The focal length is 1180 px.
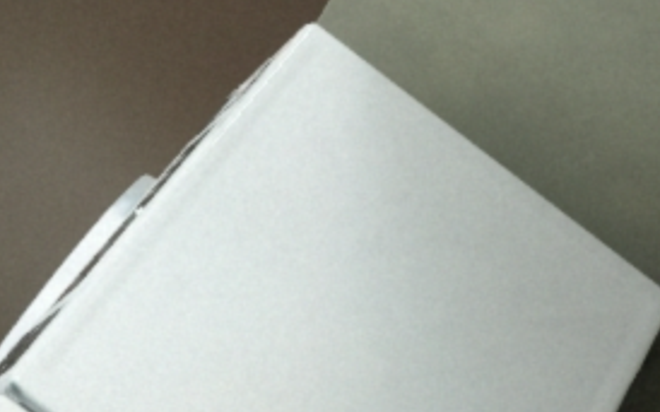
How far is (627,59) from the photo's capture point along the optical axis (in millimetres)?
1590

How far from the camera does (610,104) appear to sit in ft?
5.453

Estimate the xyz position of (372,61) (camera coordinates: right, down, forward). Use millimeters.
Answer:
(62, -219, 1835)

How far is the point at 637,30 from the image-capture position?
1549mm

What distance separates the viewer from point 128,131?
2793mm

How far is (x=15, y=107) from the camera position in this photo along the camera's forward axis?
8.911ft

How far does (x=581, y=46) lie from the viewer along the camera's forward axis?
161.3cm

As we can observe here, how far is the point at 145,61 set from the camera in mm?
2892

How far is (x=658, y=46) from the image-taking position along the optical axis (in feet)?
5.092

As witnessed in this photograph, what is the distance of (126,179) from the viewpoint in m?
2.736
